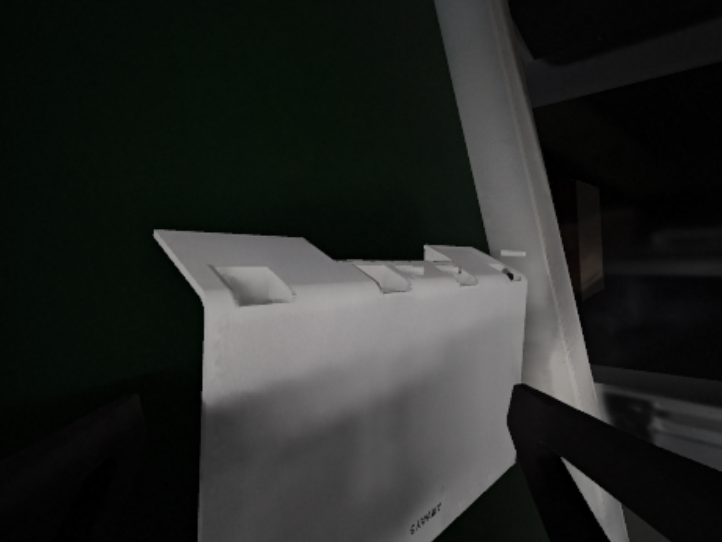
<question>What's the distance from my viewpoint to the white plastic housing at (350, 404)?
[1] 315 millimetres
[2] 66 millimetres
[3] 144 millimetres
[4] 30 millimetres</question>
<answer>3</answer>
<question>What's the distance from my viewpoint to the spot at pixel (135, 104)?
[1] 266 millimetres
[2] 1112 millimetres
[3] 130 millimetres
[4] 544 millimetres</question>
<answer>3</answer>
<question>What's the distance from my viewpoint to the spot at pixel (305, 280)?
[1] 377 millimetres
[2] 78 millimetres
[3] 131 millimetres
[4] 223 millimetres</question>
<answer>3</answer>
